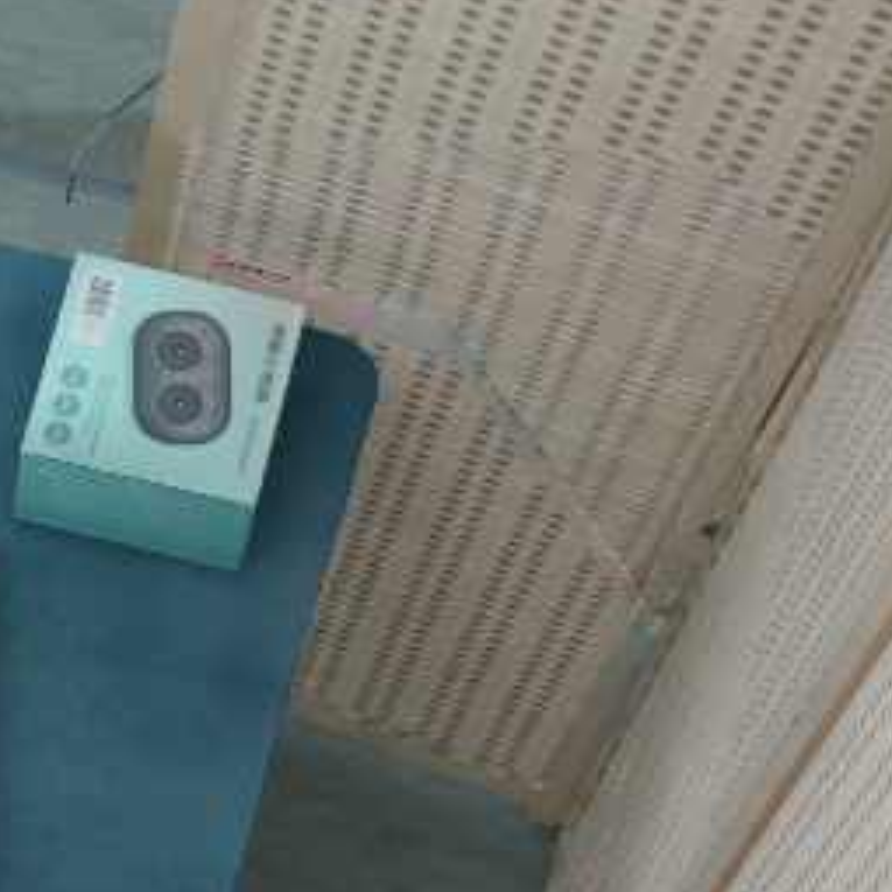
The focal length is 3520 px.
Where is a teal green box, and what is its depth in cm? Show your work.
Position in the image: (194, 379)
Opposite edges: (123, 542), (190, 276)
Apparent size = sqrt((190 - 123)^2 + (542 - 276)^2) = 274 px
Real size: about 19.0 cm
Depth = focal length * real size / apparent size = 3520 * 19.0 / 274 = 244.1 cm
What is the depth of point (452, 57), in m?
2.337
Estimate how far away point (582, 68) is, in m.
2.298
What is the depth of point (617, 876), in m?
2.600
